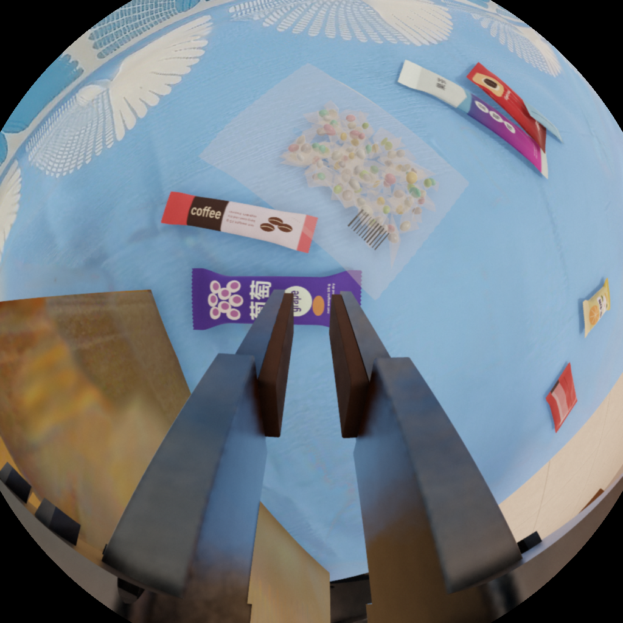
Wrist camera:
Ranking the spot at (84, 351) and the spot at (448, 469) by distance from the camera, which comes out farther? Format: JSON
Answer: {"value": "spot at (84, 351)"}
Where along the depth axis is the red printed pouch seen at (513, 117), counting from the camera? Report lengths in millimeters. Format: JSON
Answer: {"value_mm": 117}
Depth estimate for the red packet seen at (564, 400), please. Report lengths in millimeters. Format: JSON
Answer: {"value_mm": 148}
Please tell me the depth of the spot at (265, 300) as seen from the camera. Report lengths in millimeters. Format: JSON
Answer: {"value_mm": 129}
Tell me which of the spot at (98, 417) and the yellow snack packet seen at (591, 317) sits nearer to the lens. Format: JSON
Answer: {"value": "spot at (98, 417)"}
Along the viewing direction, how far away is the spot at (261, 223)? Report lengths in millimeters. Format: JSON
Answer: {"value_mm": 132}
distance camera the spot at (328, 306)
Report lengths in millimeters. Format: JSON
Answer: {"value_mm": 134}
